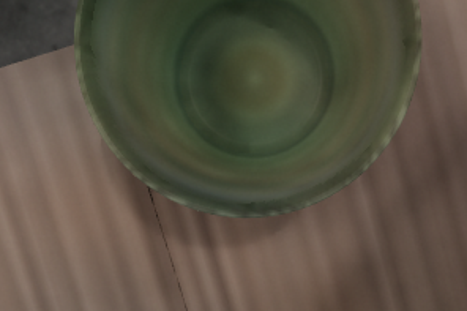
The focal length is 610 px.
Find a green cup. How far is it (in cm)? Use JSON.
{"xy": [224, 30], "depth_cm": 20.1}
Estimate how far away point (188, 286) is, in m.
0.21
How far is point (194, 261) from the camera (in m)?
0.21
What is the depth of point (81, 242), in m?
0.21
